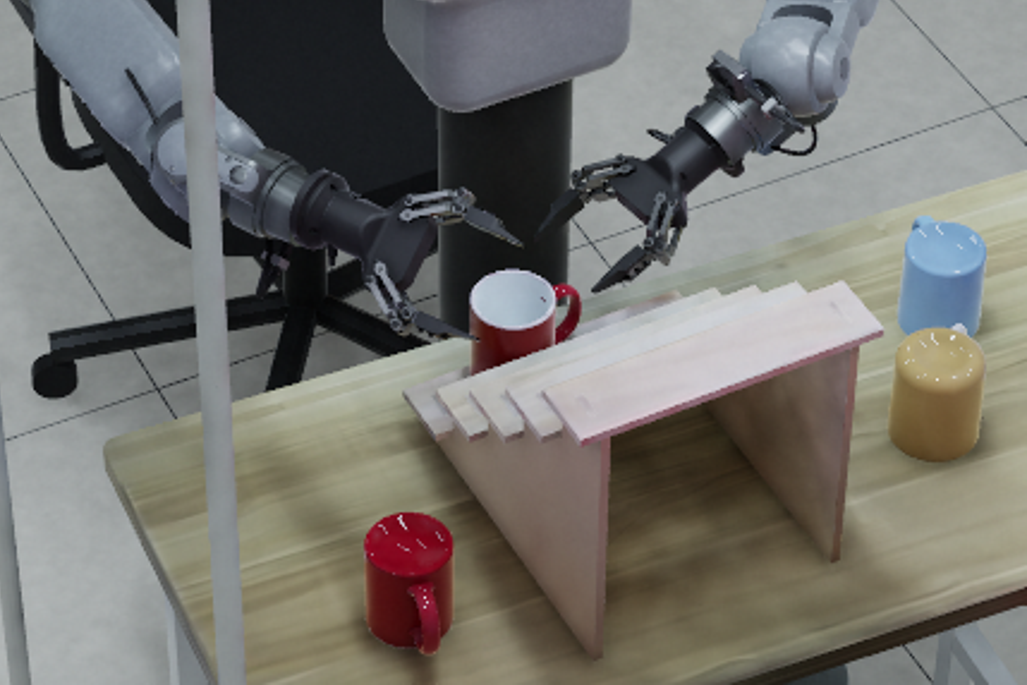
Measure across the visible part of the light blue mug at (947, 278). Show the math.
Physical size ≈ 7.7 cm
Edge pixels: (902, 273), (983, 282)
Size in the image = √((983 - 902)² + (282 - 273)²) = 81 px
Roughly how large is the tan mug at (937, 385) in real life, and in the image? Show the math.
Physical size ≈ 12.6 cm
Edge pixels: (929, 462), (944, 328)
Size in the image = √((944 - 929)² + (462 - 328)²) = 135 px
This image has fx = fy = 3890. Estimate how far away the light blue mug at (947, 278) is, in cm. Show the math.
Depth = focal length × physical size / size in the image = 3890 × 7.7 / 81 = 369.8 cm
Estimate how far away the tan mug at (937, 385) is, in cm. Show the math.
Depth = focal length × physical size / size in the image = 3890 × 12.6 / 135 = 363.1 cm
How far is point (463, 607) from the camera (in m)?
3.492
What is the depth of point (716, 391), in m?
3.289
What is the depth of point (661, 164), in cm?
361.2
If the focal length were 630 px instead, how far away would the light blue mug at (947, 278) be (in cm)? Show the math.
Depth = focal length × physical size / size in the image = 630 × 7.7 / 81 = 59.9 cm
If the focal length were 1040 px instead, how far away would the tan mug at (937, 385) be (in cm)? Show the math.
Depth = focal length × physical size / size in the image = 1040 × 12.6 / 135 = 97.1 cm
